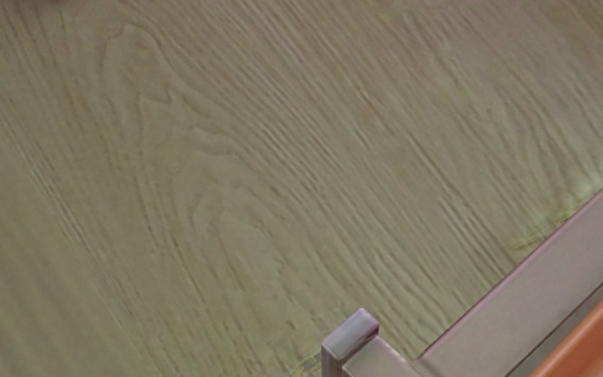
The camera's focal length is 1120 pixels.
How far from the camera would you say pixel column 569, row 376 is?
Around 34 cm
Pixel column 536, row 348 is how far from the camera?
Around 36 cm
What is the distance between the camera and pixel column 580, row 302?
Around 37 cm
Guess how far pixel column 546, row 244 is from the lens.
Around 38 cm
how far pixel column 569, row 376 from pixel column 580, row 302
Around 3 cm
